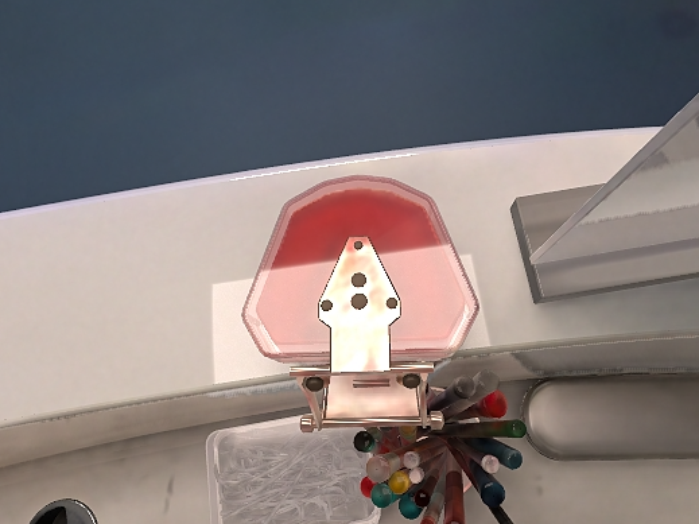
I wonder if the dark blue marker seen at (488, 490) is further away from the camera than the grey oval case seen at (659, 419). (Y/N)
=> N
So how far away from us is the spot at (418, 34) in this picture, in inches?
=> 56.5in
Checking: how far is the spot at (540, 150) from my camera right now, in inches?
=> 9.5in
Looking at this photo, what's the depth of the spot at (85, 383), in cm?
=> 22.9cm
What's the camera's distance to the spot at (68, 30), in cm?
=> 154.7cm
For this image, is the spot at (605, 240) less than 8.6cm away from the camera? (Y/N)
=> N
